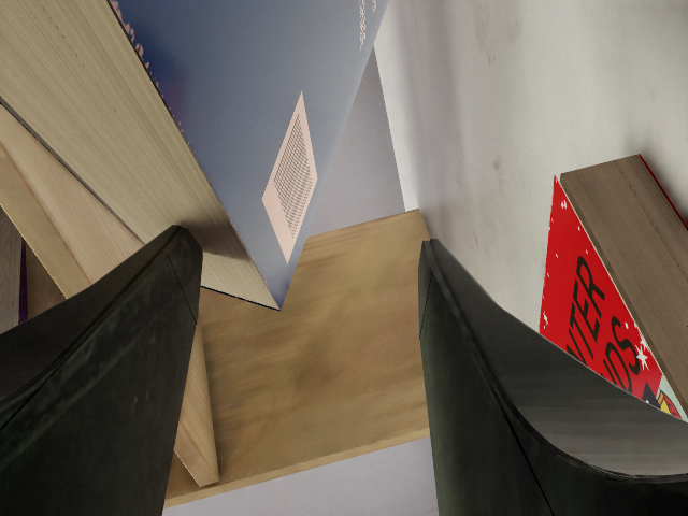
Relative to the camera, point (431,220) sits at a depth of 60.9 centimeters.
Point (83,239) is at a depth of 35.1 centimeters.
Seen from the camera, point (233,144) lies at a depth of 11.1 centimeters.
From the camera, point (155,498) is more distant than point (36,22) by 4.7 centimeters.
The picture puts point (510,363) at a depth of 8.5 centimeters.
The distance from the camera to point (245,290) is 17.8 centimeters.
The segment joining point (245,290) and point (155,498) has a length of 6.4 centimeters.
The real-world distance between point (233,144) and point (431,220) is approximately 50.5 centimeters.
